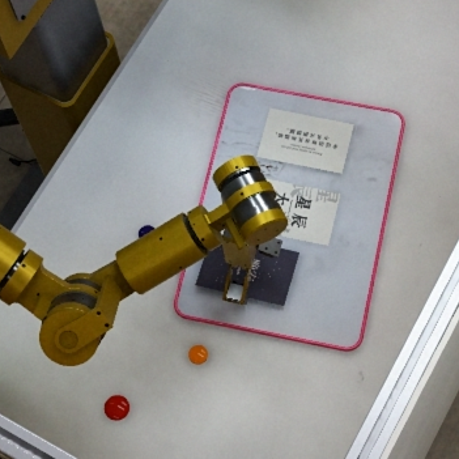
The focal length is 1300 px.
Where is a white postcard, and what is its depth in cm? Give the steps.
Position in the image: (287, 127)
Opposite edges: (263, 132), (347, 149)
Size in the image = √((347 − 263)² + (149 − 132)²) = 86 px
Physical size ≈ 14.3 cm
Depth = focal length × physical size ÷ size in the image = 1300 × 14.3 ÷ 86 = 216.2 cm
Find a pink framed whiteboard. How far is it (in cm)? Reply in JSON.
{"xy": [336, 297], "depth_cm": 203.7}
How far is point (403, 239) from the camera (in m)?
2.079
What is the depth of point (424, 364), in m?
1.250
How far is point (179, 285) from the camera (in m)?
2.055
